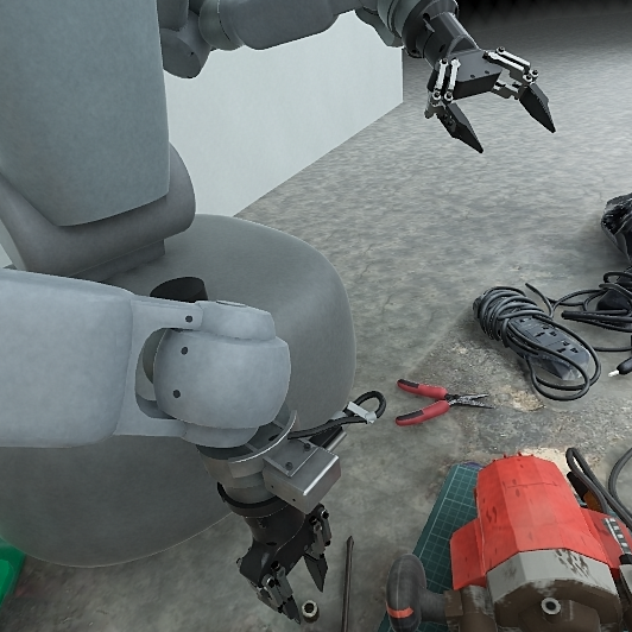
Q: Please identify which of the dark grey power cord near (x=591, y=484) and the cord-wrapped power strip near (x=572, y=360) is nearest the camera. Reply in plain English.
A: The dark grey power cord is the nearer one.
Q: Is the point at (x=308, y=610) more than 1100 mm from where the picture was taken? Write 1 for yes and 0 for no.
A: 0
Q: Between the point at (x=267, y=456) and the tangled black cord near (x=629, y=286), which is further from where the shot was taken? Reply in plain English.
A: The tangled black cord near (x=629, y=286) is more distant.
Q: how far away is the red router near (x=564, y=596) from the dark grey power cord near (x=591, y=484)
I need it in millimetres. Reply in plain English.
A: Straight line: 152 mm.
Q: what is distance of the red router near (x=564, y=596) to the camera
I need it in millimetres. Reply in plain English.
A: The depth is 372 mm.
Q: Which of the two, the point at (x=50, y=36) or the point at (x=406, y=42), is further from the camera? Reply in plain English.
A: That would be the point at (x=406, y=42).
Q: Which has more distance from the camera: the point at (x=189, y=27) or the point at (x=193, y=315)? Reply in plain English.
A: It's the point at (x=189, y=27).
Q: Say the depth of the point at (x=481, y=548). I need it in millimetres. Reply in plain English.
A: Around 449 mm.
